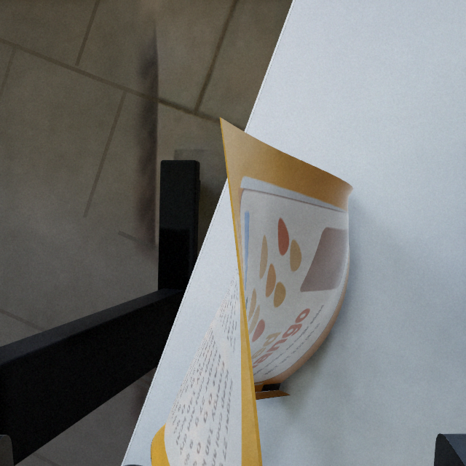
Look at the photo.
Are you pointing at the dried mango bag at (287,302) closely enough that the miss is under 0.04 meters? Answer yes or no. yes
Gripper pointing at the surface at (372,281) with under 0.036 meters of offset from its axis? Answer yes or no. no
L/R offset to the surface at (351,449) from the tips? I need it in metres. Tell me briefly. Just about 0.07 meters right.
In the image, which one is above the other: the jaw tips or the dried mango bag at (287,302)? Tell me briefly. The dried mango bag at (287,302) appears above the jaw tips in the image.
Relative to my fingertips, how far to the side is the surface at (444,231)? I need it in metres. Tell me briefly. Estimate: 0.12 meters right.
